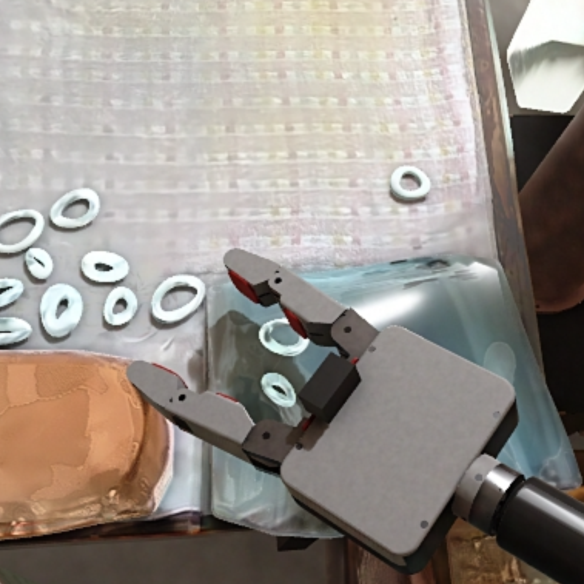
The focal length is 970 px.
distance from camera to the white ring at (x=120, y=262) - 34 in
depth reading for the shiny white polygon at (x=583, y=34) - 66 in
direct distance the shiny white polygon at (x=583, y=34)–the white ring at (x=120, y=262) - 44 in
